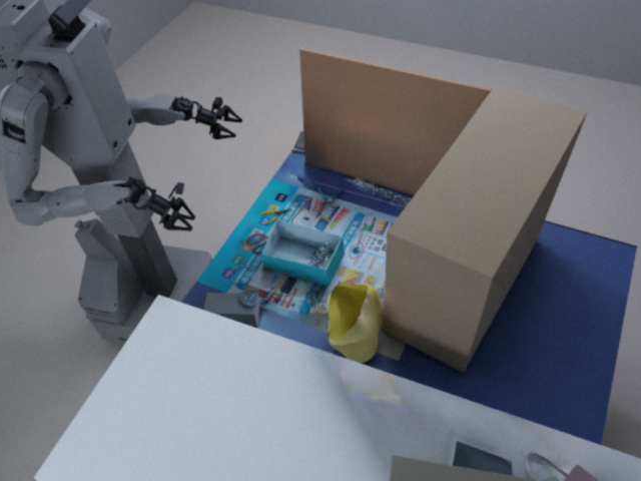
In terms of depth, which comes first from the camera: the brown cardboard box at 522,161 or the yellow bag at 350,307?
the brown cardboard box
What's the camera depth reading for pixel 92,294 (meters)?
2.59 metres
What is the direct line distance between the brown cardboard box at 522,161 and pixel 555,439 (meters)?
0.77 metres
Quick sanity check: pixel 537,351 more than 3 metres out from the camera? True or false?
false
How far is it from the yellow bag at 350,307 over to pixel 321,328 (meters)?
0.13 metres
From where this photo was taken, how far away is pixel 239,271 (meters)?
2.17 metres
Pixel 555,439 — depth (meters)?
1.52 metres
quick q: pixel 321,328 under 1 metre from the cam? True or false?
false
